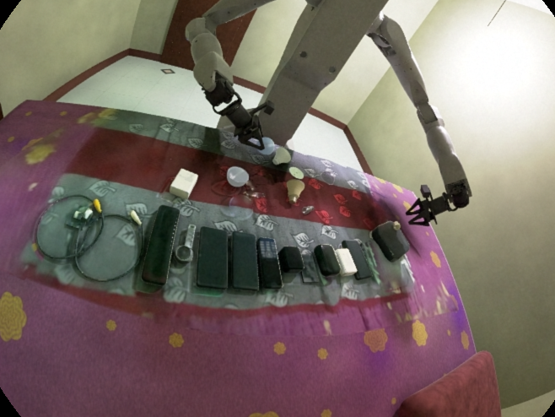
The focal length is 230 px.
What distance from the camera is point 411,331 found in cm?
54.4

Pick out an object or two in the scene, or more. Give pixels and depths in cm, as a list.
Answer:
- keypad phone (270, 256): 50.4 cm
- black rectangular slab (211, 271): 41.9 cm
- long black case (160, 237): 40.6 cm
- black glossy case (332, 268): 53.7 cm

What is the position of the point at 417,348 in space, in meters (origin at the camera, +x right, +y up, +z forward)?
(0.416, -0.419, 0.510)

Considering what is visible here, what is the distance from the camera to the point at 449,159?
0.667m

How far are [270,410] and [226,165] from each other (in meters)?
0.613

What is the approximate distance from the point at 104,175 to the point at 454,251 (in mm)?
1943

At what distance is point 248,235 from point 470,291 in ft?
5.117

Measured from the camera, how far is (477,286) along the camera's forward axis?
3.441 ft

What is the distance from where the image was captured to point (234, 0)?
1.915 ft

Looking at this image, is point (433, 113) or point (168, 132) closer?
point (168, 132)

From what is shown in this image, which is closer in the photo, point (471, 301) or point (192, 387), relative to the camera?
point (192, 387)

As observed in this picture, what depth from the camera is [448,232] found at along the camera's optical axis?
1391 mm

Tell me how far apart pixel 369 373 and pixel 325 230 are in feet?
1.366

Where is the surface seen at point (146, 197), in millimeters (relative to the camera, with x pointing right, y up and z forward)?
(-297, 26, 463)

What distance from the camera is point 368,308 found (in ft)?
1.775

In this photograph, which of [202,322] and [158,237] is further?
[158,237]

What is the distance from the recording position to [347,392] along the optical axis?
14.44 inches

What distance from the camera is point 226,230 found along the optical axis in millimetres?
512
